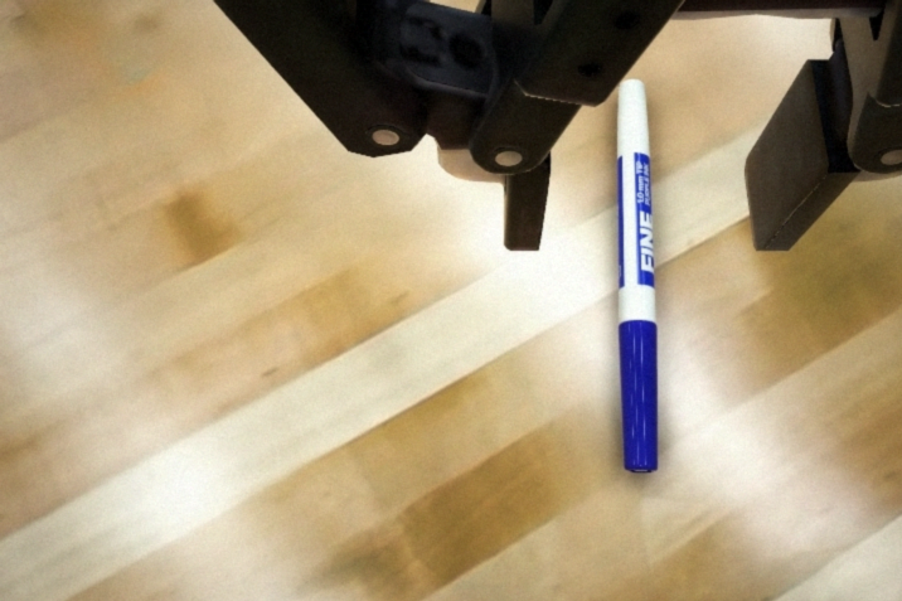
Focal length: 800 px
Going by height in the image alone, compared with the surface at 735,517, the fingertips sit higher.
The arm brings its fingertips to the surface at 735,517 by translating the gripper 4 cm right, 5 cm down and 10 cm forward.
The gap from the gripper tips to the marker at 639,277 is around 9 cm.
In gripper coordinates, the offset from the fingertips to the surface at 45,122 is 19 cm left, 8 cm up and 9 cm forward.
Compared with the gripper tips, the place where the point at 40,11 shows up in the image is higher.
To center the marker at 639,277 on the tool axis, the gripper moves 2 cm right and 2 cm up.
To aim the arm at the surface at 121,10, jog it 17 cm left and 13 cm up.
